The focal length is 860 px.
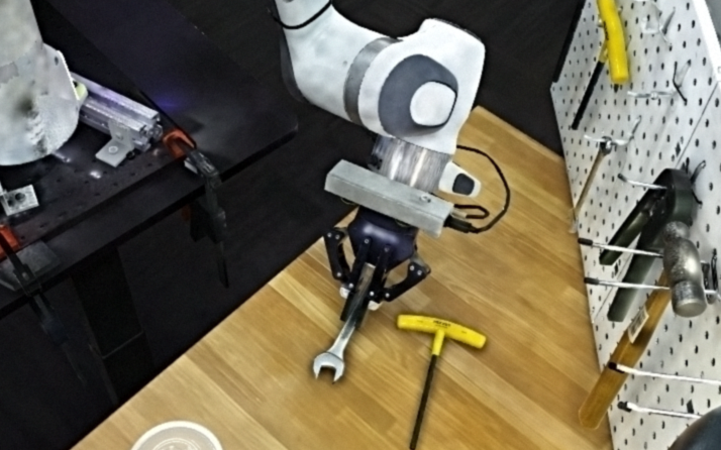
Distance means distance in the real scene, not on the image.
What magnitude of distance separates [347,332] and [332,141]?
1.248 m

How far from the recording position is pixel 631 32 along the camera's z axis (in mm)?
959

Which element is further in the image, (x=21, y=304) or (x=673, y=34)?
(x=21, y=304)

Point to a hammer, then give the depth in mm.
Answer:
[686,254], 680 mm

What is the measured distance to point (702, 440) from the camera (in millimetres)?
480

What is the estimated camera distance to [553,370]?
1.010 metres

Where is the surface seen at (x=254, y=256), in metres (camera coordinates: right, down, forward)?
(-0.243, 0.073, 1.985)

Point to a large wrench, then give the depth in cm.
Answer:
(336,355), 99.5 cm

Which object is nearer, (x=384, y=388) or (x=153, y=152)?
(x=384, y=388)

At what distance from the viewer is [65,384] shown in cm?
177.6

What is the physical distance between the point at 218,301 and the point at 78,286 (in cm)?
71.9

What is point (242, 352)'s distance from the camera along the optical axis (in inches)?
39.68

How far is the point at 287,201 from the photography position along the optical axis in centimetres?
208.7

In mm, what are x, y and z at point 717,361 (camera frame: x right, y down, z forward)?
(294, 112, 712)

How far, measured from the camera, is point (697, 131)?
765 mm

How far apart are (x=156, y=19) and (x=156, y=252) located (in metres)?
0.805

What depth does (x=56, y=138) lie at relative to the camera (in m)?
1.040

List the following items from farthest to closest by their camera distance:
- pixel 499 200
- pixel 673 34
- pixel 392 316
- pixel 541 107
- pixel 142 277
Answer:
1. pixel 541 107
2. pixel 142 277
3. pixel 499 200
4. pixel 392 316
5. pixel 673 34

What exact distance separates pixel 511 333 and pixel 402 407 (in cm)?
16.6
